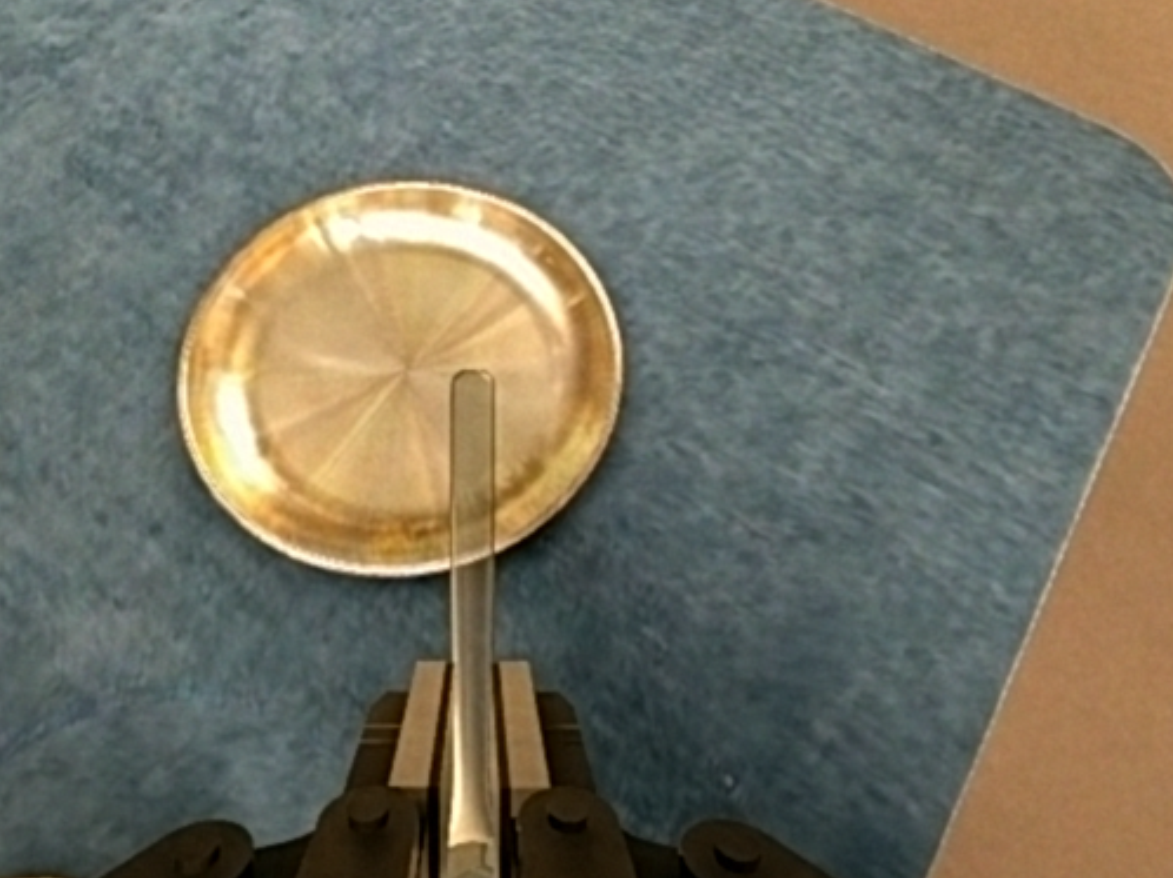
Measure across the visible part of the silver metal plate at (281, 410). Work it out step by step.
Physical span ≈ 13.9 cm
Opposite edges: (176, 378), (621, 378)
Span in pixels = 621 - 176 = 445 px
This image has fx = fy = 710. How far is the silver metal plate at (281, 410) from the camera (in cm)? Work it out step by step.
Distance from the camera = focal length · physical span / span in pixels = 710 · 13.9 / 445 = 22.2 cm
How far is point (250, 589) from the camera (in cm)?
20.4
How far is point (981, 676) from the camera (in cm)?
19.4
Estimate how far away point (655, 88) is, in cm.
29.8
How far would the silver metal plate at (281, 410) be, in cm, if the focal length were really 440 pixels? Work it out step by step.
Distance from the camera = focal length · physical span / span in pixels = 440 · 13.9 / 445 = 13.7 cm
